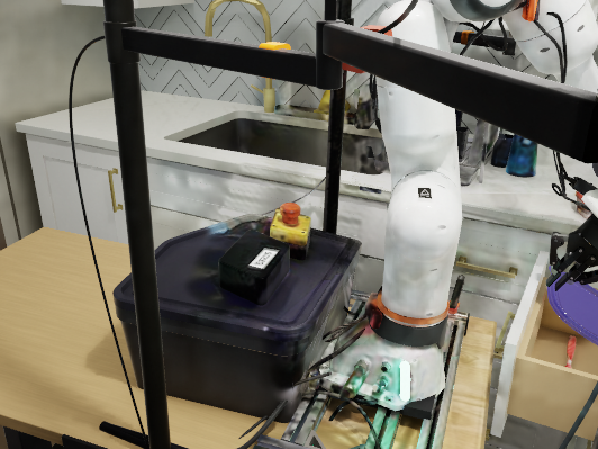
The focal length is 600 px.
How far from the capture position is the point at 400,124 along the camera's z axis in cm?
83.3

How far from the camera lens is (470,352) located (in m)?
1.20

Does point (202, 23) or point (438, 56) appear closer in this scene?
point (438, 56)

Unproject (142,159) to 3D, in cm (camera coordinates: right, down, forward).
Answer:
(-19.0, -7.9, 72.9)

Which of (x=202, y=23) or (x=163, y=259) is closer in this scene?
(x=163, y=259)

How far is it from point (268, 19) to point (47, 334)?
4.510 feet

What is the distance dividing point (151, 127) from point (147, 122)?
3.20 inches

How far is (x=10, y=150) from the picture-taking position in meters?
2.17

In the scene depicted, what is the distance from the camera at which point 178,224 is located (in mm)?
1937

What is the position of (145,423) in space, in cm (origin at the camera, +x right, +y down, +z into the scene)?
(-25.6, 33.2, 100.6)

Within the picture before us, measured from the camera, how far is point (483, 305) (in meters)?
1.51

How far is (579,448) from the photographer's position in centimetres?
154.7

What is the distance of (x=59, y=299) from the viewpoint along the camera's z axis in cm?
134.0

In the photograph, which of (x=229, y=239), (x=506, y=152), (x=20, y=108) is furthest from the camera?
(x=20, y=108)

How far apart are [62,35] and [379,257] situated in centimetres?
151.1

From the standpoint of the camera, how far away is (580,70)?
3.123 feet

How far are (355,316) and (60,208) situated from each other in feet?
4.59
